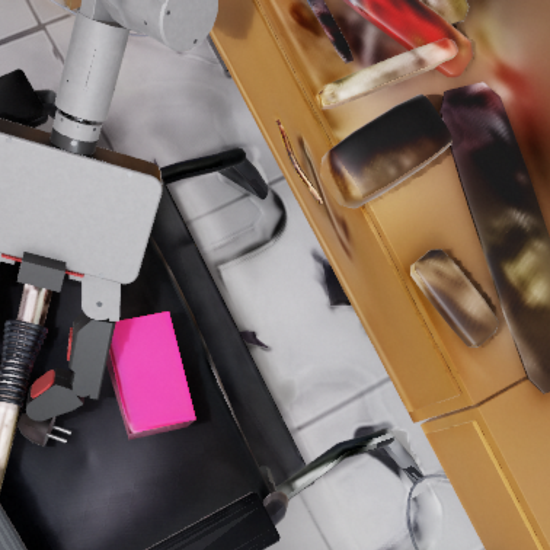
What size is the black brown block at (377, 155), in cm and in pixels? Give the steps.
Actual size: about 12.5 cm
Edges: (328, 189), (439, 115)
Size in the image = sqrt((439 - 328)^2 + (189 - 115)^2) = 133 px
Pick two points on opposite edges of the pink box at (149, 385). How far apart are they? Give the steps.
Actual size: about 12.5 cm
Edges: (133, 318), (161, 431)
Size in the image = sqrt((161 - 133)^2 + (431 - 318)^2) = 116 px
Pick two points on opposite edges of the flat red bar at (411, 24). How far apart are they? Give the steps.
Actual size: about 4.8 cm
Edges: (398, 42), (426, 5)
Size in the image = sqrt((426 - 398)^2 + (42 - 5)^2) = 46 px
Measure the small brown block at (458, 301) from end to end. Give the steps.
Actual size: about 10.0 cm
Edges: (422, 256), (487, 338)
Size in the image = sqrt((487 - 422)^2 + (338 - 256)^2) = 105 px
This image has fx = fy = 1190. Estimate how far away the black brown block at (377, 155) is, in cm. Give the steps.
Depth = focal length * actual size / size in the image = 1190 * 12.5 / 133 = 111.8 cm
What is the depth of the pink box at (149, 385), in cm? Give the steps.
Depth = focal length * actual size / size in the image = 1190 * 12.5 / 116 = 128.2 cm
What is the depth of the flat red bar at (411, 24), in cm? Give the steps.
Depth = focal length * actual size / size in the image = 1190 * 4.8 / 46 = 124.2 cm
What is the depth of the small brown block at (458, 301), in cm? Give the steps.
Depth = focal length * actual size / size in the image = 1190 * 10.0 / 105 = 113.3 cm
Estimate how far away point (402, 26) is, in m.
1.148
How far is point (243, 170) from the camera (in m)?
1.969
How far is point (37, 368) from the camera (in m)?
1.312
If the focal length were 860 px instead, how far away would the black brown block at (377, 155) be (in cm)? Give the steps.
Depth = focal length * actual size / size in the image = 860 * 12.5 / 133 = 80.8 cm
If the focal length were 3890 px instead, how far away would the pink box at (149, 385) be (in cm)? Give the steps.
Depth = focal length * actual size / size in the image = 3890 * 12.5 / 116 = 419.2 cm
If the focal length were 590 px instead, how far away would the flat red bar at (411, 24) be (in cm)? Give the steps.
Depth = focal length * actual size / size in the image = 590 * 4.8 / 46 = 61.6 cm
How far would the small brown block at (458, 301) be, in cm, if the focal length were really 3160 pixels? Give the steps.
Depth = focal length * actual size / size in the image = 3160 * 10.0 / 105 = 301.0 cm
